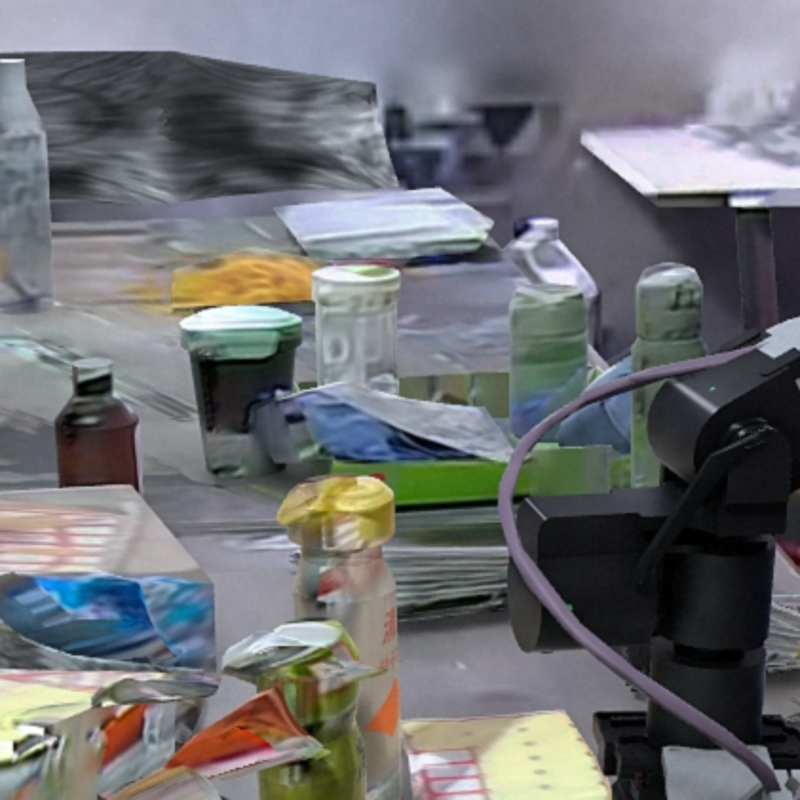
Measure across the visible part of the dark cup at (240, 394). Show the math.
True size ≈ 15.3 cm
Endpoints: (240, 305), (240, 478)
Size in pixels = 478 - 305 = 173 px
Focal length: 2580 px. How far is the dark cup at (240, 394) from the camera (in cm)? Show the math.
Depth = focal length * true size / size in pixels = 2580 * 15.3 / 173 = 228.2 cm
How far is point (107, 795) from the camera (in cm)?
152.7
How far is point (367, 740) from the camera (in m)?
1.555
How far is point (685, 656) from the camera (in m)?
1.261
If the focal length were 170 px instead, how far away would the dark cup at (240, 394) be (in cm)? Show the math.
Depth = focal length * true size / size in pixels = 170 * 15.3 / 173 = 15.0 cm
